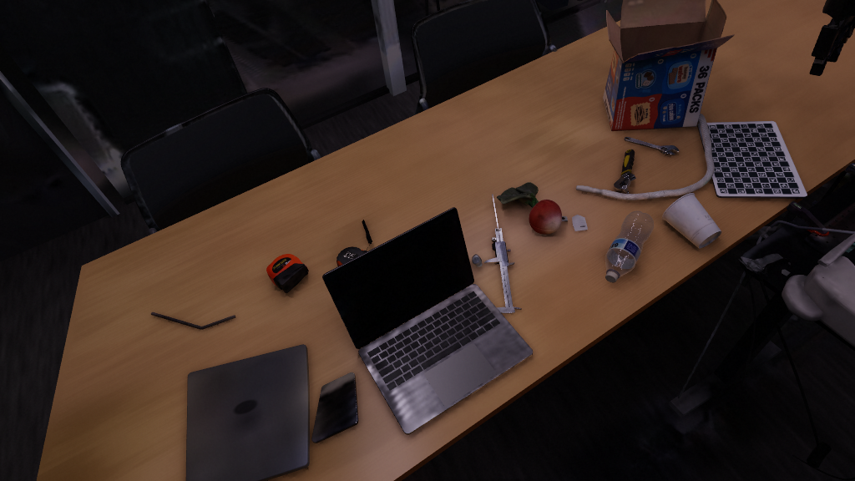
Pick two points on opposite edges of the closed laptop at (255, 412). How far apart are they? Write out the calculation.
Physical size ≈ 25.5 cm
Opposite edges: (187, 412), (309, 412)
Size in pixels = 309 − 187 = 122 px
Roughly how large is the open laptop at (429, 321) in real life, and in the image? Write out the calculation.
Physical size ≈ 34.6 cm
Opposite edges: (386, 241), (469, 395)
Size in pixels = √((469 − 386)² + (395 − 241)²) = 175 px
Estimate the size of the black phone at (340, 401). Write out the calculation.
Physical size ≈ 12.1 cm
Opposite edges: (334, 435), (345, 375)
Size in pixels = √((345 − 334)² + (435 − 375)²) = 61 px
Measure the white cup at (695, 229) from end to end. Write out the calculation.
Physical size ≈ 13.0 cm
Opposite edges: (674, 201), (707, 245)
Size in pixels = √((707 − 674)² + (245 − 201)²) = 55 px
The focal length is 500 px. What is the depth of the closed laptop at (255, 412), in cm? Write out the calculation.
Depth = focal length × physical size / size in pixels = 500 × 25.5 / 122 = 104.5 cm
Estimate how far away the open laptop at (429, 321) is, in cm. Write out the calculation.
Depth = focal length × physical size / size in pixels = 500 × 34.6 / 175 = 98.9 cm
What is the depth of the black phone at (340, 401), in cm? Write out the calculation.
Depth = focal length × physical size / size in pixels = 500 × 12.1 / 61 = 99.2 cm
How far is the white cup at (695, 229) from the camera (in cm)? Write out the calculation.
Depth = focal length × physical size / size in pixels = 500 × 13.0 / 55 = 118.2 cm
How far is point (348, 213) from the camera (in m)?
1.35
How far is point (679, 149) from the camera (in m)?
1.39
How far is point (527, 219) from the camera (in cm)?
127.5
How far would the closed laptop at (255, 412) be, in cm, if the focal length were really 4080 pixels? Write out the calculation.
Depth = focal length × physical size / size in pixels = 4080 × 25.5 / 122 = 852.8 cm
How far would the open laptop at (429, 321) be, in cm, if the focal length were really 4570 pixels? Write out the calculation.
Depth = focal length × physical size / size in pixels = 4570 × 34.6 / 175 = 903.6 cm
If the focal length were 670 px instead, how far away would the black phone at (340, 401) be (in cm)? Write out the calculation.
Depth = focal length × physical size / size in pixels = 670 × 12.1 / 61 = 132.9 cm
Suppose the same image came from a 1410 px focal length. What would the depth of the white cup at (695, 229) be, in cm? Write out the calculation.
Depth = focal length × physical size / size in pixels = 1410 × 13.0 / 55 = 333.3 cm
